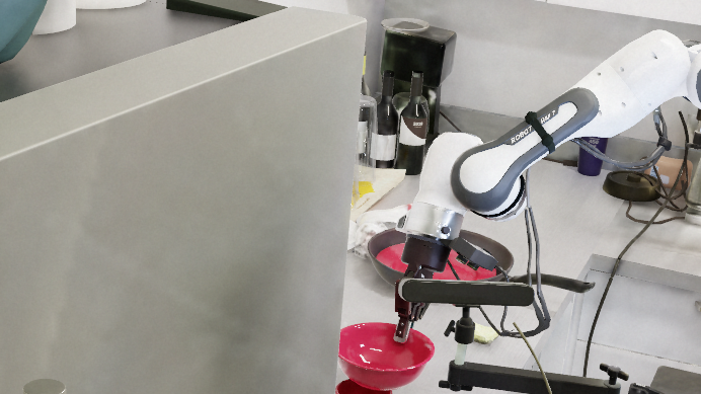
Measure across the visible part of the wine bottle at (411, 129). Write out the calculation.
Physical size ≈ 27.3 cm
Edge pixels: (408, 175), (417, 71)
Size in the image = √((417 - 408)² + (175 - 71)²) = 104 px
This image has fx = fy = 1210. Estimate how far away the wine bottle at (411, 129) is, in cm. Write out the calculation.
Depth = focal length × physical size / size in the image = 1210 × 27.3 / 104 = 317.6 cm
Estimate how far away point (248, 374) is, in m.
1.09
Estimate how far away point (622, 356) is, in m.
2.90
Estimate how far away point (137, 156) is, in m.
0.83
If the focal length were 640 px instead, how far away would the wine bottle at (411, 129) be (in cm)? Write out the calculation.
Depth = focal length × physical size / size in the image = 640 × 27.3 / 104 = 168.0 cm
